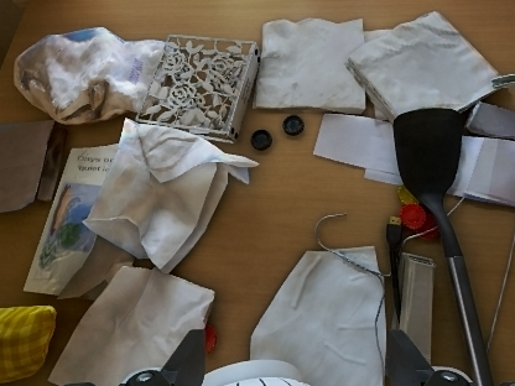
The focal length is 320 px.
1. How much should the claw move across and up or down to aim at the openwork rectangular holder at pixel (244, 83)?
[A] left by 7.3 centimetres / down by 22.9 centimetres
[B] right by 7.3 centimetres / up by 22.9 centimetres
[C] right by 7.3 centimetres / down by 22.9 centimetres
[D] left by 7.3 centimetres / up by 22.9 centimetres
D
2. Compute the lateral displacement of the white tissue at pixel (305, 325) from the center of the fingertips.
Right by 1.3 centimetres.
3. Which way is the yellow sack at pixel (21, 335) from the gripper, left or right?
[A] right
[B] left
B
4. To reach the spot at (121, 88), how far do I go left or right, up or down, forward or back?
[A] right by 25.5 centimetres / down by 22.3 centimetres / forward by 28.9 centimetres
[B] left by 25.5 centimetres / down by 22.3 centimetres / forward by 28.9 centimetres
[C] left by 25.5 centimetres / up by 22.3 centimetres / forward by 28.9 centimetres
[D] right by 25.5 centimetres / up by 22.3 centimetres / forward by 28.9 centimetres
C
